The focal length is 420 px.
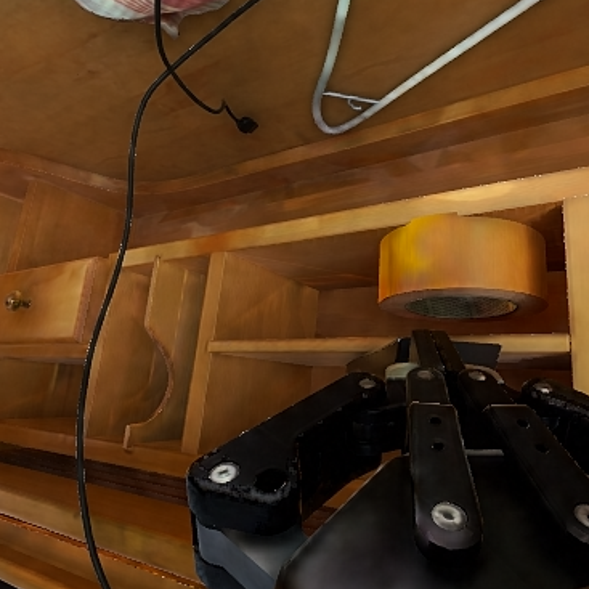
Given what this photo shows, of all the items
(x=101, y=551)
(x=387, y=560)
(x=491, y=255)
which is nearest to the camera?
(x=387, y=560)

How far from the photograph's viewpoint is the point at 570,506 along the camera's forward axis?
67 millimetres

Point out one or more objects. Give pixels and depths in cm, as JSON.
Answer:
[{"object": "tape roll", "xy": [432, 252], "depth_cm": 24.4}, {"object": "desk drawer", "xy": [66, 316], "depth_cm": 45.0}, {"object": "black cable", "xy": [247, 127], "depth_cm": 43.7}]

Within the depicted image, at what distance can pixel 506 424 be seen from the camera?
0.090m

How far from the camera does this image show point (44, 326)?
47.2cm

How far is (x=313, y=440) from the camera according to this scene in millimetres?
102

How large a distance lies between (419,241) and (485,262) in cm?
4.3

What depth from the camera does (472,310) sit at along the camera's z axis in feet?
1.024

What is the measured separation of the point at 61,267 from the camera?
1.572 ft

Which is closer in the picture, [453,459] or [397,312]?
[453,459]

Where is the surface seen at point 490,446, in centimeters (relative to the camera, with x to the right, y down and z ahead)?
(5.0, 3.8, 9.6)

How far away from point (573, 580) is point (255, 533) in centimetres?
5.7

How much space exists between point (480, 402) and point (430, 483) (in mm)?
41

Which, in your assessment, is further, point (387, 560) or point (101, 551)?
point (101, 551)

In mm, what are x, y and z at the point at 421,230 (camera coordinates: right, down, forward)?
(84, -40, 252)

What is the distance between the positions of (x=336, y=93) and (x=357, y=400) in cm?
34.0

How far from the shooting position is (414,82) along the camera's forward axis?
0.342m

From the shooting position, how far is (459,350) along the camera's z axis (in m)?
0.181
